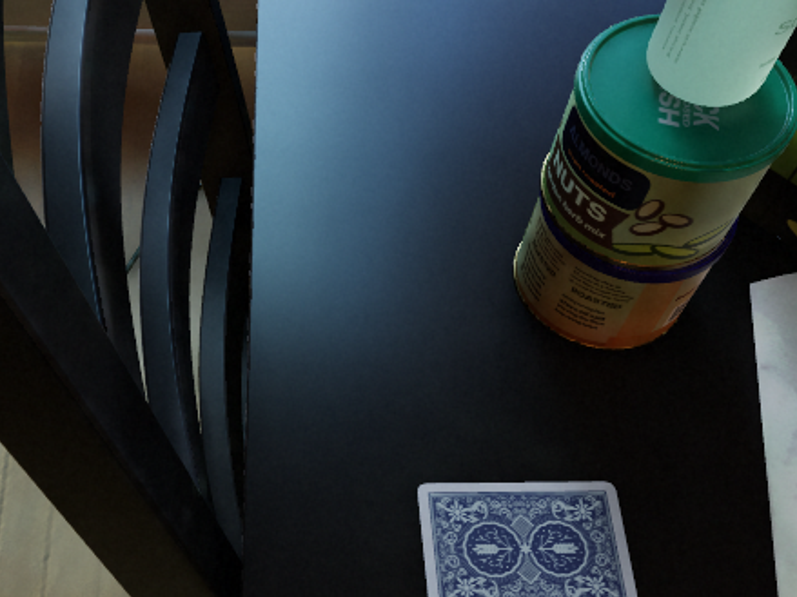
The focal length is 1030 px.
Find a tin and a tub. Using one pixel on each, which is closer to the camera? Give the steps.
Tin: at (636, 320), depth ≈ 47.2 cm
Tub: at (638, 224), depth ≈ 41.8 cm
Depths: 41.8 < 47.2
Answer: tub
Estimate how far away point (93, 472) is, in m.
0.34
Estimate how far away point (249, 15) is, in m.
1.62
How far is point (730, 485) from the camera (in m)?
0.46
